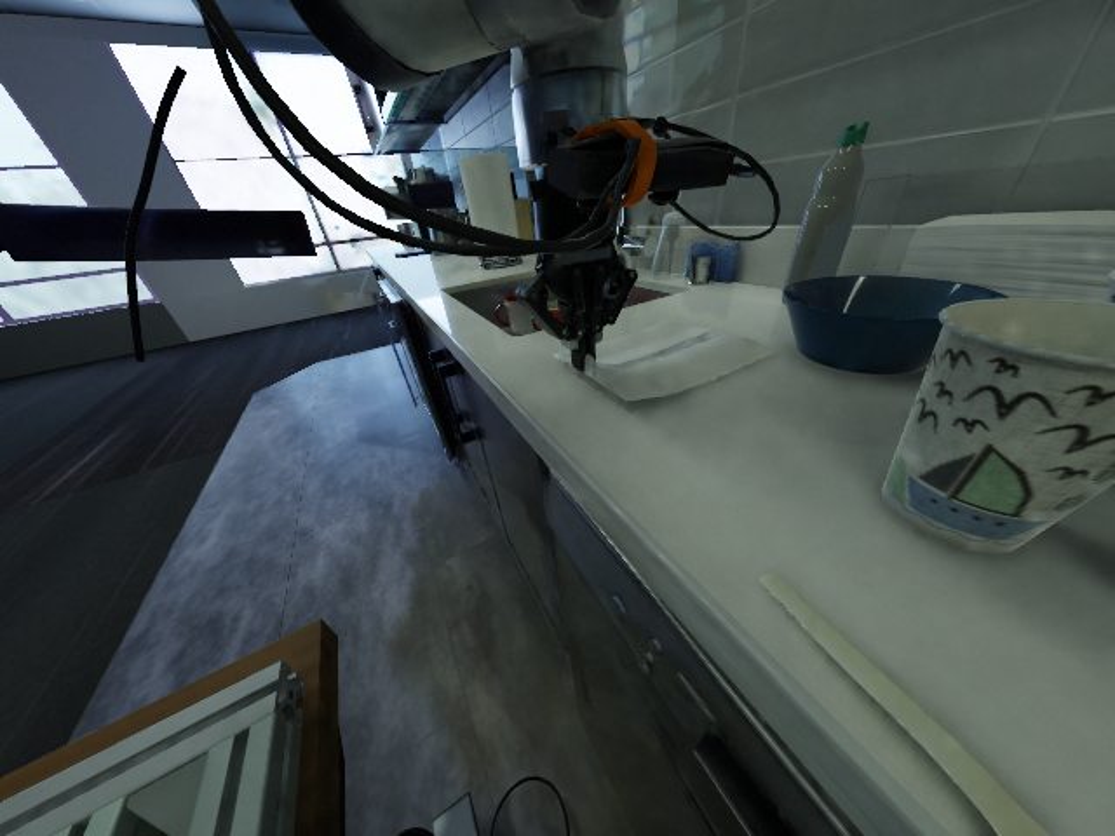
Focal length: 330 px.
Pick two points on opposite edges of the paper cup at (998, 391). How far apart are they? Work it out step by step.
True span: about 13.4 cm
Opposite edges: (998, 299), (998, 553)
Apparent span = 553 - 299 = 254 px
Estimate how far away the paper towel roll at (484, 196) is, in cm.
111.2
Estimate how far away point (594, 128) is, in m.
0.203
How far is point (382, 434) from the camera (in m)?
1.953
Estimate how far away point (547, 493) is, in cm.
35.1
